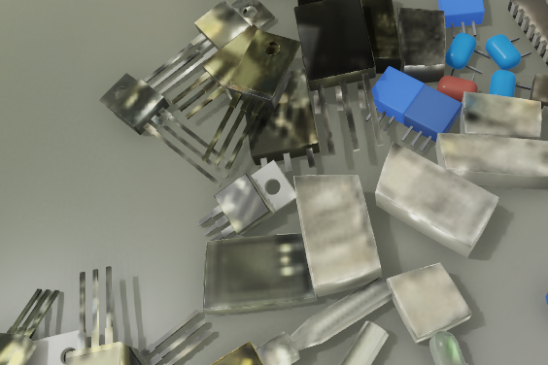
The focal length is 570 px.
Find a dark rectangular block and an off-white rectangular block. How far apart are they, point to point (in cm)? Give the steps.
Dark rectangular block: at (255, 282), depth ≈ 12.2 cm
Off-white rectangular block: at (343, 241), depth ≈ 11.8 cm
Offset across the image ≈ 2.1 cm
Depth offset = 12.2 - 11.8 = 0.4 cm
Straight-line distance = sqrt(offset across the image^2 + depth offset^2) = sqrt(2.1^2 + 0.4^2) = 2.1 cm
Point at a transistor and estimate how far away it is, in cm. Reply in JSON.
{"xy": [216, 66], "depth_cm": 14.2}
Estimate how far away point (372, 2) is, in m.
0.141
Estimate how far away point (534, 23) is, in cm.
13.7
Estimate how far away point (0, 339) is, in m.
0.119
